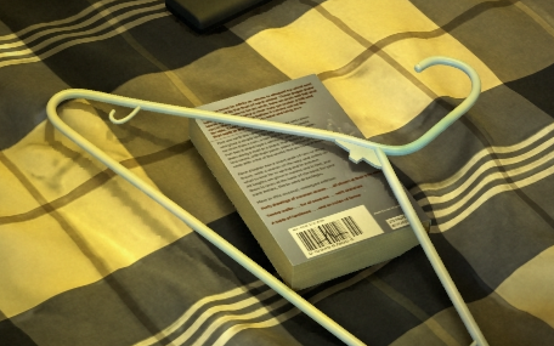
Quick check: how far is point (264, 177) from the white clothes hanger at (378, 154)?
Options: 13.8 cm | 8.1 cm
8.1 cm
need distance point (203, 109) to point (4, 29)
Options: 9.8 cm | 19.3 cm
19.3 cm
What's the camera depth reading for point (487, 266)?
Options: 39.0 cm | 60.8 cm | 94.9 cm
94.9 cm
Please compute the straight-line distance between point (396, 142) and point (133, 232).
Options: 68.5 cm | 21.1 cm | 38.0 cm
21.1 cm
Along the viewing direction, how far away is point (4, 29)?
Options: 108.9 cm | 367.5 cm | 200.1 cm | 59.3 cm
108.9 cm
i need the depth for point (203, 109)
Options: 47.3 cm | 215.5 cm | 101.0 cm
101.0 cm
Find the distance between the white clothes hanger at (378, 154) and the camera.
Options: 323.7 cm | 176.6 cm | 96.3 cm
96.3 cm
